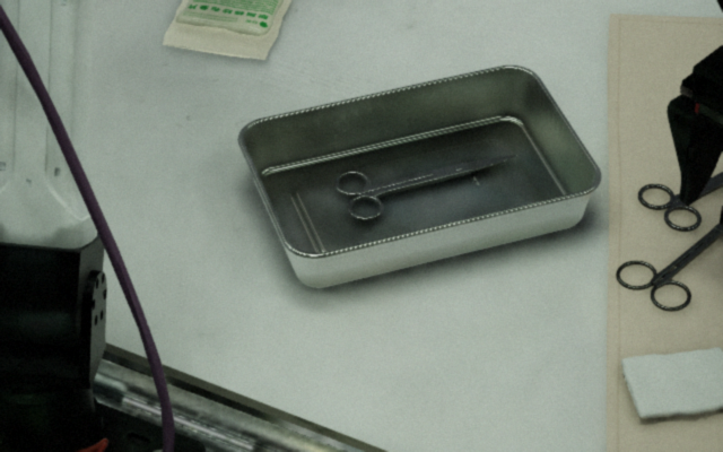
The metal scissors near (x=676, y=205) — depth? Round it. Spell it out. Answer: One hundred forty-two centimetres.
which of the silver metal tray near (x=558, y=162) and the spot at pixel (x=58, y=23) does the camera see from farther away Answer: The silver metal tray near (x=558, y=162).
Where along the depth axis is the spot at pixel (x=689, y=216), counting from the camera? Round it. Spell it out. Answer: One hundred forty-two centimetres.
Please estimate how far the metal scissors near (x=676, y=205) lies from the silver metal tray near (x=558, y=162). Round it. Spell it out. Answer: Nine centimetres.
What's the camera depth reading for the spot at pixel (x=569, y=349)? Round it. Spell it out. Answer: One hundred thirty-two centimetres.
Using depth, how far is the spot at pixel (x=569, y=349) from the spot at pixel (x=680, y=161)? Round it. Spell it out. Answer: Fifteen centimetres.
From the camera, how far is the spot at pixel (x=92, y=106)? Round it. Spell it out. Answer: One hundred fifty-two centimetres.
